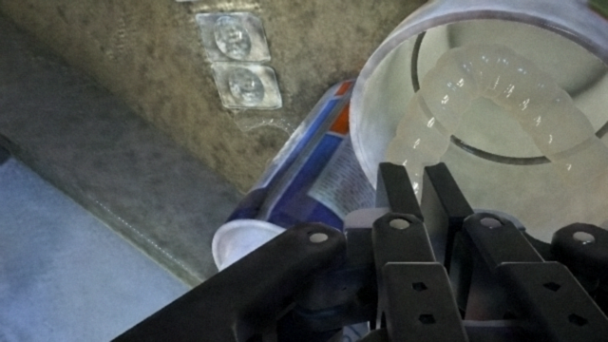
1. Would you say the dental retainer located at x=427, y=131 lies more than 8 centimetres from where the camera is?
Yes.
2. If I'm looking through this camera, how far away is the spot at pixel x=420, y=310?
9.3 centimetres.
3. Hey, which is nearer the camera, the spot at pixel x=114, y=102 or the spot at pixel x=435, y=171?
The spot at pixel x=435, y=171.
